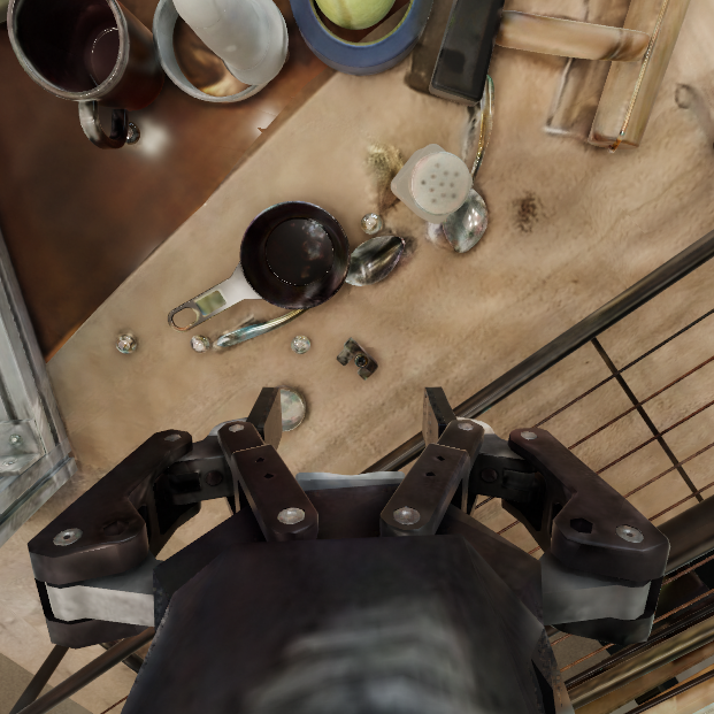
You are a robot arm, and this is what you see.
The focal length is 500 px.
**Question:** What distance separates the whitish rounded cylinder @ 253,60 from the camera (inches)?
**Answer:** I'd estimate 14.1in.

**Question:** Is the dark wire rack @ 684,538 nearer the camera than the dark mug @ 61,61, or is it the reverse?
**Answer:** The dark wire rack is closer.

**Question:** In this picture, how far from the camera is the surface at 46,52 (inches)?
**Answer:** Approximately 14.0in.

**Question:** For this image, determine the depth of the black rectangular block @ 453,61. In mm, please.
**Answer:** Estimated at 372mm.

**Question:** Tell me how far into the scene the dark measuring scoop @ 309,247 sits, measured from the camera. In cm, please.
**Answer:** About 44.6cm.

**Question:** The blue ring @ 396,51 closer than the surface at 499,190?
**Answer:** yes

